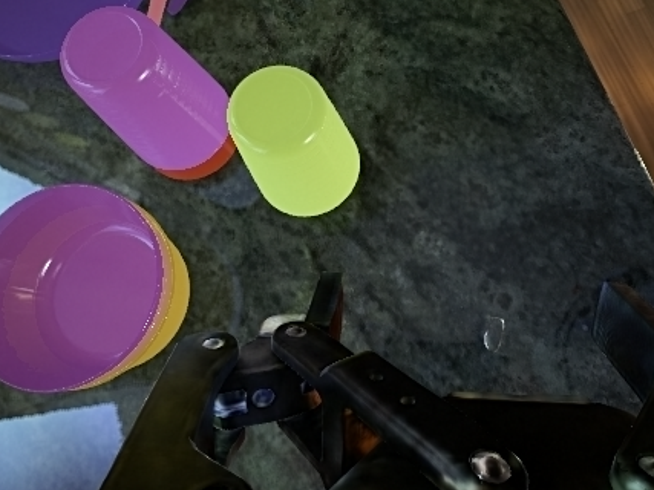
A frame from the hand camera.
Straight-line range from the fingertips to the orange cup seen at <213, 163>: 24 centimetres.
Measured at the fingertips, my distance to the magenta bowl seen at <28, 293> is 29 centimetres.
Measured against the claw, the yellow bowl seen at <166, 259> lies left.
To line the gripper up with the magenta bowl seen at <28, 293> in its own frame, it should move 26 centimetres left and 6 centimetres down.
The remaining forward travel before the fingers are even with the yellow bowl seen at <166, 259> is 10 centimetres.
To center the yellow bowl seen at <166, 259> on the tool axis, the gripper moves 16 centimetres left and 3 centimetres down.
